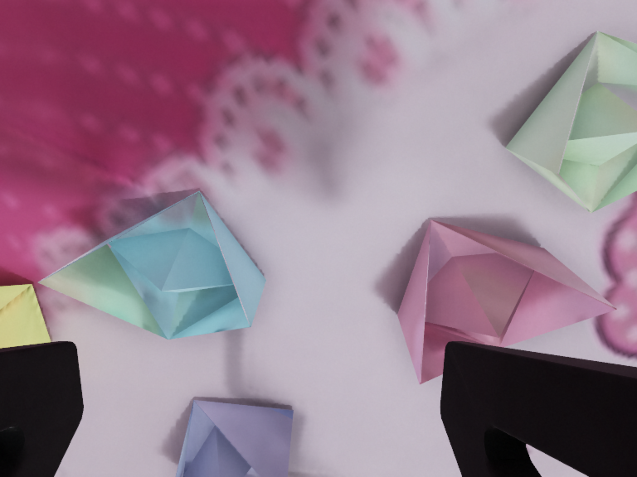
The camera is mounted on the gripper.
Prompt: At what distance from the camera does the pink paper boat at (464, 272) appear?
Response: The pink paper boat at (464, 272) sits about 4.7 inches away.

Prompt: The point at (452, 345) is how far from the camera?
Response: It's 2.6 inches away.

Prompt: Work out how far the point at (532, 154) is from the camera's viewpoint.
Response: 4.0 inches or so.

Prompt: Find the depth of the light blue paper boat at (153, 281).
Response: 3.9 inches or so.

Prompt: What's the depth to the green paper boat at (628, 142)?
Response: Estimated at 4.1 inches.

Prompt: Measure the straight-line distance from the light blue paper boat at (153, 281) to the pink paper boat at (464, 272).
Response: They're about 3.5 inches apart.

